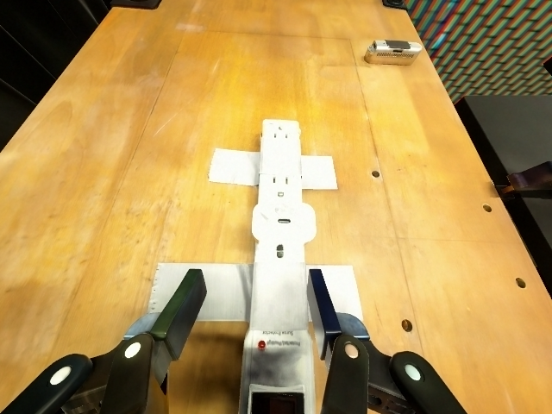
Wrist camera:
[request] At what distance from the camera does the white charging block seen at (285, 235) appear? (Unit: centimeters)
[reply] 11.0
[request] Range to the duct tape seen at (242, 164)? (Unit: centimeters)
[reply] 21.0
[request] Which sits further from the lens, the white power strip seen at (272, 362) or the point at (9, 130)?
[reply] point at (9, 130)
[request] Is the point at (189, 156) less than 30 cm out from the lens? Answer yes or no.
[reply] yes
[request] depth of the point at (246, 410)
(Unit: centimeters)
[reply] 11.0
